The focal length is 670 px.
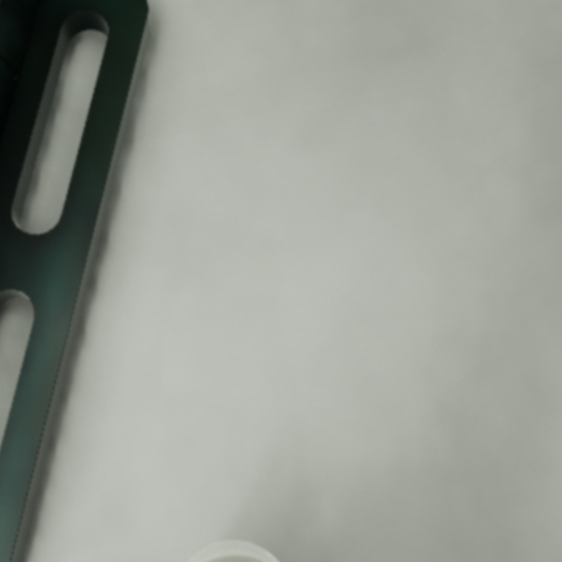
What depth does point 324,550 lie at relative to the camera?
14.7 cm

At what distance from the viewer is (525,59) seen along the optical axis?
184 millimetres

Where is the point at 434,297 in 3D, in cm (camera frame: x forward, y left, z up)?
(16.5, -3.6, -0.4)

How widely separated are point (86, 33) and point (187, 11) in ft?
0.088

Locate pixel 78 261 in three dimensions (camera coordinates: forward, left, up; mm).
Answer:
(149, 46, 4)

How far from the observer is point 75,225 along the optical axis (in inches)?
5.95

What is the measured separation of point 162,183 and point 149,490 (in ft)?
0.242

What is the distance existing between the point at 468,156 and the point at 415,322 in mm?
45

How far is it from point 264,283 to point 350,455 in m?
0.045

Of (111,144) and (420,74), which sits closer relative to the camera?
(111,144)

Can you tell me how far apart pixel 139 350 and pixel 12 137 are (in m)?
0.059

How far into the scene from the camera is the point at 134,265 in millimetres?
159

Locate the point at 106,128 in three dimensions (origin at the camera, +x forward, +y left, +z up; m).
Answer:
(0.158, 0.042, 0.036)

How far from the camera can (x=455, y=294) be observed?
0.166m

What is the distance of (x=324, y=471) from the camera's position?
152 millimetres

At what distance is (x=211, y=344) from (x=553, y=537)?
88 mm

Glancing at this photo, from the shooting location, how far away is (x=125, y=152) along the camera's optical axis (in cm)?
16.6

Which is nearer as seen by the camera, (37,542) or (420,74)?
(37,542)

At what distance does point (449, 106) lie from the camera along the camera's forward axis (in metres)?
0.178

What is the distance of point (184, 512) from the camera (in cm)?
14.6
